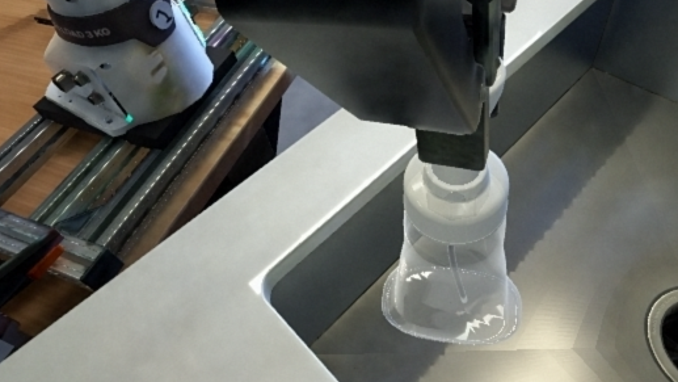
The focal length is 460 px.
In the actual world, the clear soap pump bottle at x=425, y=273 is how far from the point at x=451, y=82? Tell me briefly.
Around 14.7 cm.
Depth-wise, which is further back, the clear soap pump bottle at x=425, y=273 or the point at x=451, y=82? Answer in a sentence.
The more distant is the clear soap pump bottle at x=425, y=273.
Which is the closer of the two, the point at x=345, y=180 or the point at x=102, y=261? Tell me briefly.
Should be the point at x=345, y=180.
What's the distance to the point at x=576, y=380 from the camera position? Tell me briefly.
Close to 42.5 cm.
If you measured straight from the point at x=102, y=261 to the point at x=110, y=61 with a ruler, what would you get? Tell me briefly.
Just about 21.3 cm.
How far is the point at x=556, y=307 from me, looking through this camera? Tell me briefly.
Close to 46.3 cm.
